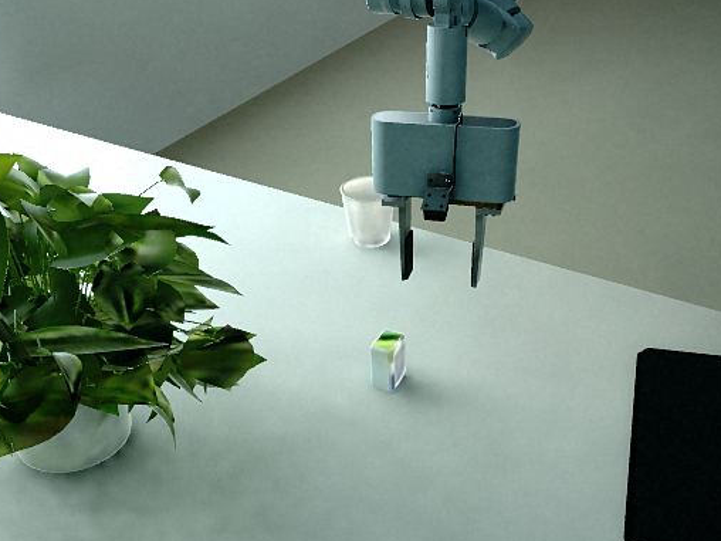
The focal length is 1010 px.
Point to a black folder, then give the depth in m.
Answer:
(693,429), 1.114 m

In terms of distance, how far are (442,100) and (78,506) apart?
1.879 feet

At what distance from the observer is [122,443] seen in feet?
3.730

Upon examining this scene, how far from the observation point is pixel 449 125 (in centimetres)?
105.4

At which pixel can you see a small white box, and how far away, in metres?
[385,348], 1.181 metres

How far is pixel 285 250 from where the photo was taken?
149.5 centimetres

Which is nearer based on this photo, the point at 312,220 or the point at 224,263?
the point at 224,263

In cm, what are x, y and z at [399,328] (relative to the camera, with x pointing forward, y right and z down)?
(131.7, 5.1, 7.6)

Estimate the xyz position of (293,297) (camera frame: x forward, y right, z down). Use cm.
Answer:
(138.8, -9.3, 3.7)

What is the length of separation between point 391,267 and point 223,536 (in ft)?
1.764

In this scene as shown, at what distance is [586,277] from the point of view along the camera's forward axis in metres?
1.406

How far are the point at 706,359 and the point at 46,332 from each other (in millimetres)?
767

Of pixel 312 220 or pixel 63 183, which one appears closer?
pixel 63 183

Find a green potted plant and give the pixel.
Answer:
(47, 347)

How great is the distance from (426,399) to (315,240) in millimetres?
408

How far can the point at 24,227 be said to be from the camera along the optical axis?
3.647 ft

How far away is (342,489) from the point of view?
42.16 inches

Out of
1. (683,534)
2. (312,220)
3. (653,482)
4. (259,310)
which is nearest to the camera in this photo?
(683,534)

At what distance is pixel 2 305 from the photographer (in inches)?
39.48

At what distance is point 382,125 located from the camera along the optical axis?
3.522 ft
